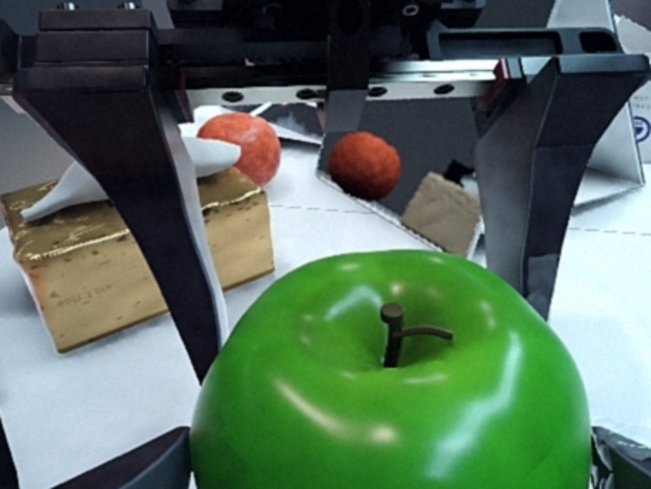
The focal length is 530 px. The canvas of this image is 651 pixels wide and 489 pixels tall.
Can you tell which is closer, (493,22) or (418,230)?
(493,22)

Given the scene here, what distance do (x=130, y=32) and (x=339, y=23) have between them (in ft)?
0.156

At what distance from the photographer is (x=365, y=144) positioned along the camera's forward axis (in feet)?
1.398

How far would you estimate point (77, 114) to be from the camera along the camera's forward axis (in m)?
0.114

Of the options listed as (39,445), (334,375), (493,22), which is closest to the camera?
(334,375)

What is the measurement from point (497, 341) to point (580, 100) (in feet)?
0.229

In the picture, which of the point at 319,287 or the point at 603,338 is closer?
the point at 319,287

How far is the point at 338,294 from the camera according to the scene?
11.1cm

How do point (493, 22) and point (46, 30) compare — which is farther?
point (493, 22)

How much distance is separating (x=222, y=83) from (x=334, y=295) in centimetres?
6.7

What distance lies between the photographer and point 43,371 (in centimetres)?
28.7

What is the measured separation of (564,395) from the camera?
0.089 m

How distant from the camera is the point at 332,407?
0.085m

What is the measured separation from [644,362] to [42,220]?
12.93 inches

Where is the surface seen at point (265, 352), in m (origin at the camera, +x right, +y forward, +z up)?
(-0.010, 0.094, -0.019)

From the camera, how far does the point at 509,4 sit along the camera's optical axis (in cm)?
31.3

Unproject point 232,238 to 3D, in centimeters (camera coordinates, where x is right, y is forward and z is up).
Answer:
(-5.5, 32.2, 0.4)

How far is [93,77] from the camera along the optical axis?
4.36 inches

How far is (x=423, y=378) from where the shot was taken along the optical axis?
88 millimetres

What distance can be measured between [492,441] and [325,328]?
37 mm

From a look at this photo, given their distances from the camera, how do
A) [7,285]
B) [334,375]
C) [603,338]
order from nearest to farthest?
[334,375]
[603,338]
[7,285]

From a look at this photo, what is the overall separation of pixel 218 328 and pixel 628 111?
1.233 ft

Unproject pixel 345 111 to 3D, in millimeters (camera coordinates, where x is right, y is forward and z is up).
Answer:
(6, 146, 37)
